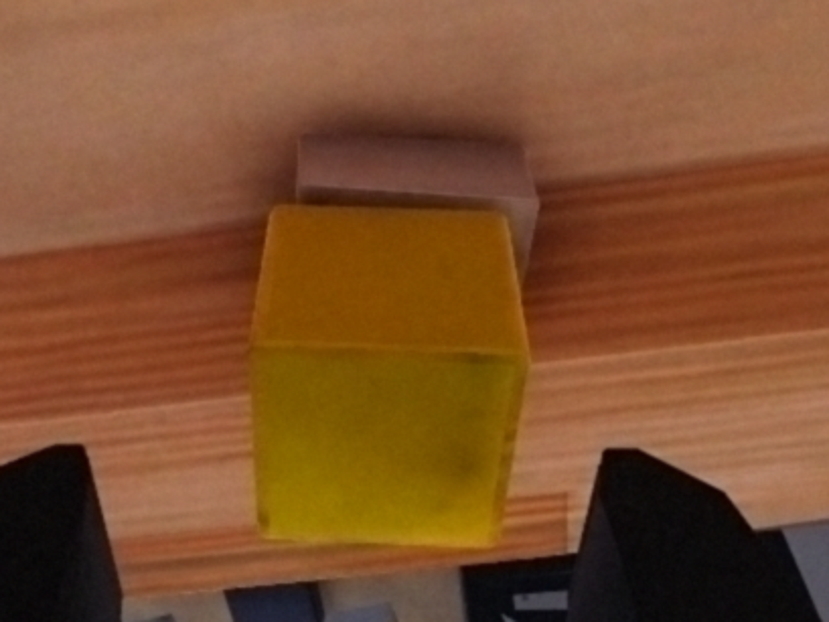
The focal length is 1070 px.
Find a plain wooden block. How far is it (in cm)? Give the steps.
Pixel: (323, 173)
Endpoints: (298, 172), (534, 223)
Size in pixels = √((534 - 298)² + (223 - 172)²) = 241 px
Actual size ≈ 3.0 cm
Distance = focal length × actual size / size in pixels = 1070 × 3.0 / 241 = 13.3 cm
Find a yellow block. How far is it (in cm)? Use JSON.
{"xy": [392, 335], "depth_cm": 11.0}
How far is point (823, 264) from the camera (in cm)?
15.4
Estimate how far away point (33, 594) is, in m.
0.083
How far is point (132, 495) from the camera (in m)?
0.185
